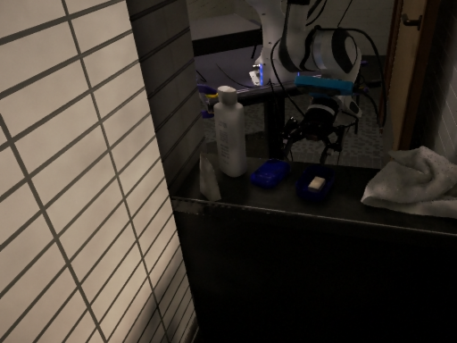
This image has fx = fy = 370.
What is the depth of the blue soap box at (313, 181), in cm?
87.1
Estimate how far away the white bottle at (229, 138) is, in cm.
91.9
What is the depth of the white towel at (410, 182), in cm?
81.5
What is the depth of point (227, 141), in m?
0.879
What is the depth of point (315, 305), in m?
0.944
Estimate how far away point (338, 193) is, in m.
0.846
